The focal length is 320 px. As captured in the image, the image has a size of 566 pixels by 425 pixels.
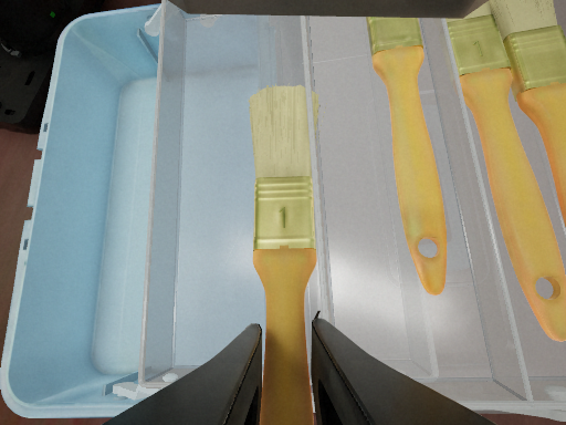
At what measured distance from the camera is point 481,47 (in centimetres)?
13.3

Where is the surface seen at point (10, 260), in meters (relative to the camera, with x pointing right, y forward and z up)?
(-0.223, 0.263, -0.039)

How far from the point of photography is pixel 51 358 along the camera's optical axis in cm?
19.7

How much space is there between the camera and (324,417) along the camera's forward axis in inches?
3.06

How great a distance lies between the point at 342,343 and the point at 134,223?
0.734 ft

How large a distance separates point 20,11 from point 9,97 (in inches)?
2.84

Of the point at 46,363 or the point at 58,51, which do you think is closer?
the point at 46,363

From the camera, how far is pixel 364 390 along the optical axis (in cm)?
5.0

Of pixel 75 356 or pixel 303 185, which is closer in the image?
pixel 303 185

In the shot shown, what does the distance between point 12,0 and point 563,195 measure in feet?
1.250

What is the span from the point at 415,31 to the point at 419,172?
0.064m

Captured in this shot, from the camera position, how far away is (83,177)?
23.6 cm

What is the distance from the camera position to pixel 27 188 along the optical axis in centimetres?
28.0

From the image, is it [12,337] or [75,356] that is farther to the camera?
[75,356]

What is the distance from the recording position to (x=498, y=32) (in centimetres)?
13.4

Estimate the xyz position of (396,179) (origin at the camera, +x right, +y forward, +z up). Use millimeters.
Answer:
(45, 128, 13)

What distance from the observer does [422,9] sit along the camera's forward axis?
0.019 metres

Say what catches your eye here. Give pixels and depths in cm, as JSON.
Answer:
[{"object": "yellow paintbrush", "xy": [279, 130], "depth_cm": 12.3}]
